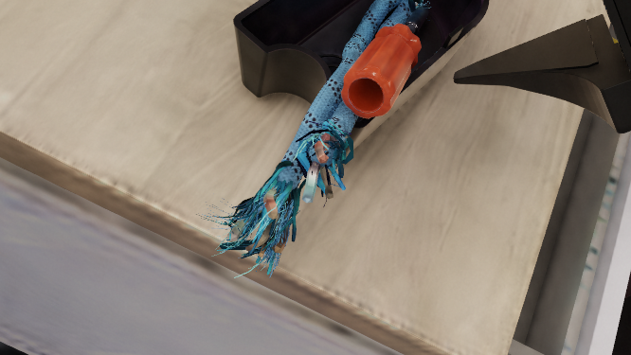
- farther from viewpoint the blue rope near 269,238 vs pixel 621,46: the blue rope near 269,238
- the orange screwdriver near 364,94 depth: 38cm
- 3D dist the orange screwdriver near 364,94 to the blue rope near 269,238: 10cm
- direct distance pixel 205,94–pixel 219,189: 7cm
- pixel 495,183 depth (from camera): 47cm
- depth to pixel 133,134: 43cm
- sensor-to-pixel 187,44 distance: 47cm
